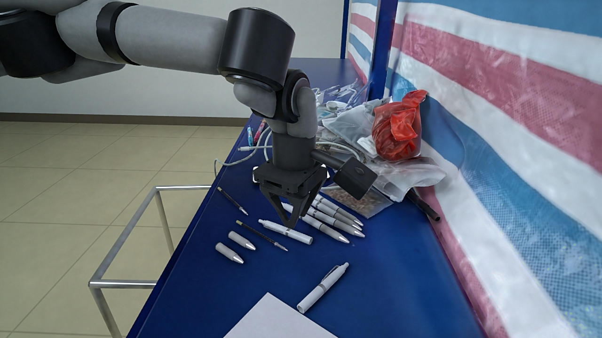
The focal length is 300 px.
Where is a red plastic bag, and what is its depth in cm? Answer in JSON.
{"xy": [403, 124], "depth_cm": 54.7}
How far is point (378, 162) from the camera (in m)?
0.61
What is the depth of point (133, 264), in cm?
139.5
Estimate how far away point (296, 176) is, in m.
0.37
